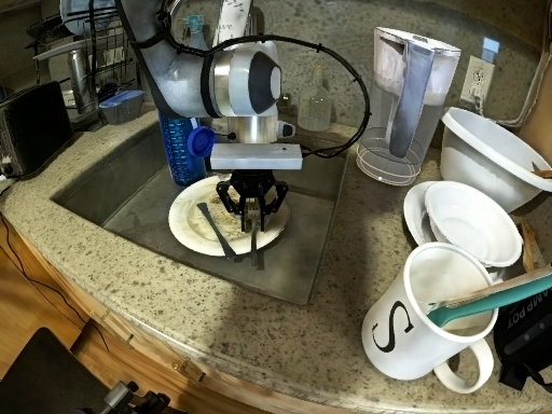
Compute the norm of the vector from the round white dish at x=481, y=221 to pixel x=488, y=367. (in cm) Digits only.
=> 30.9
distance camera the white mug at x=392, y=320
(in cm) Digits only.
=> 17.4
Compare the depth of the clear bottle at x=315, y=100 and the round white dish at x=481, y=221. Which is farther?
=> clear bottle
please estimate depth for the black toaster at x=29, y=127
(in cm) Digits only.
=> 38.7
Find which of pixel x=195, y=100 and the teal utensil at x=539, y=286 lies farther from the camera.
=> pixel x=195, y=100
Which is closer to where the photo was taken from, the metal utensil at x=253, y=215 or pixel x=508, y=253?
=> pixel x=508, y=253
